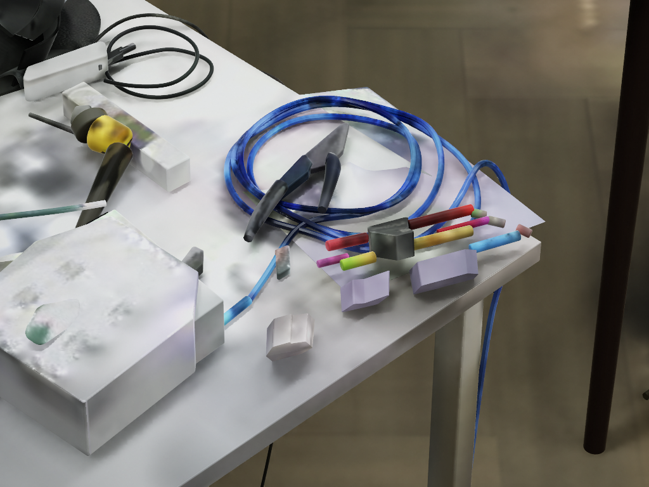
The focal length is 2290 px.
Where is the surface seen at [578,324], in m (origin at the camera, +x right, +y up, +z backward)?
(0.345, -0.110, -3.116)

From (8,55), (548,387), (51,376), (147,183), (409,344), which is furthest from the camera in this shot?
(548,387)

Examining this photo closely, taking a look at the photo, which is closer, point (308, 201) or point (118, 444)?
point (118, 444)

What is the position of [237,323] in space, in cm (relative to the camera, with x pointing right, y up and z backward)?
(-7.6, -7.0, -201.0)

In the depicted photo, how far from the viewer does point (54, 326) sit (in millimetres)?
1901

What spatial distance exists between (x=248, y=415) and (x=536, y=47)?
1803 mm

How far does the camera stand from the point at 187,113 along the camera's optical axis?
7.366ft

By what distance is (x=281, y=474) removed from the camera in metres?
2.894

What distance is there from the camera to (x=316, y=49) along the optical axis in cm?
361.0

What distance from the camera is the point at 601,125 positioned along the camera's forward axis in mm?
3463

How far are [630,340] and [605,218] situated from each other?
260mm

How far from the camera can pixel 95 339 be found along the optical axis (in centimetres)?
190.0

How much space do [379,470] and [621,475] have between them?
1.004ft

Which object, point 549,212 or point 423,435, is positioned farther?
point 549,212

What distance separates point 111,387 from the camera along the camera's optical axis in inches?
73.42

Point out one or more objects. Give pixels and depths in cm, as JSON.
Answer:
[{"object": "charger", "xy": [89, 66], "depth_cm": 227.0}, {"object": "pliers", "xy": [315, 163], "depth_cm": 215.8}]

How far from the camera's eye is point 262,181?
7.100 feet

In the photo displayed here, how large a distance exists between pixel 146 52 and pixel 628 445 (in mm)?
959
